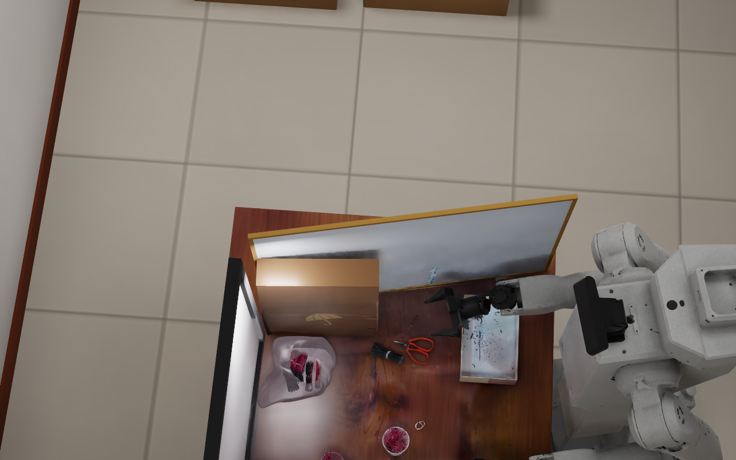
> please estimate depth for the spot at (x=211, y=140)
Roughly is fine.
approx. 4.8 meters
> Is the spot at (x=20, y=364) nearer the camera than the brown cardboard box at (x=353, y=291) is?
no
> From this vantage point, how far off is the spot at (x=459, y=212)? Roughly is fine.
approx. 3.3 meters
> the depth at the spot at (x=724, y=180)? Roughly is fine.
approx. 4.8 meters
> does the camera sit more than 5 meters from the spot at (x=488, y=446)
no
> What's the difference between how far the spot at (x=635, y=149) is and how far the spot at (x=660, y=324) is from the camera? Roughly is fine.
approx. 1.8 meters
